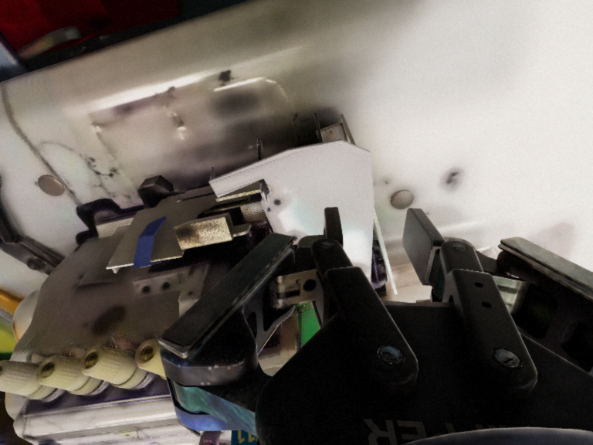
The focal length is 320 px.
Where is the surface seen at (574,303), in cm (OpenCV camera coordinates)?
(8.3, 2.4, 9.6)

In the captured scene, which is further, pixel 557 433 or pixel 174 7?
pixel 174 7

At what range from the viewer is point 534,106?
0.337m

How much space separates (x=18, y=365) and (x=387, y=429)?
0.893 ft

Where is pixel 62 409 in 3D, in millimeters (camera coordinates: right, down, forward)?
(-174, 139, 239)

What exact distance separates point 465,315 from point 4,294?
63.1 cm

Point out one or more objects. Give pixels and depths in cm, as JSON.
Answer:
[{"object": "white plate", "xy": [298, 209], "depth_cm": 26.6}, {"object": "blue strip", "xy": [146, 255], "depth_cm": 28.8}]

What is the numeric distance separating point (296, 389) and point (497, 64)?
1.197 feet

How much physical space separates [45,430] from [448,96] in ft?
1.497

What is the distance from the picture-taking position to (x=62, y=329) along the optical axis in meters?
0.282

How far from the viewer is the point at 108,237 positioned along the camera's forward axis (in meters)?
0.410

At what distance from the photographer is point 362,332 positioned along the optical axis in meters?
0.077

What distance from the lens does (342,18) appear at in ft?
0.951

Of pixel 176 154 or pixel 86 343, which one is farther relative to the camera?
pixel 176 154

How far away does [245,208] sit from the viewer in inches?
10.89

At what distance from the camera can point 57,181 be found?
37.8cm

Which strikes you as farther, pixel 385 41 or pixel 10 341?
pixel 10 341

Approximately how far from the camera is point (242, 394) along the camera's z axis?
0.076m
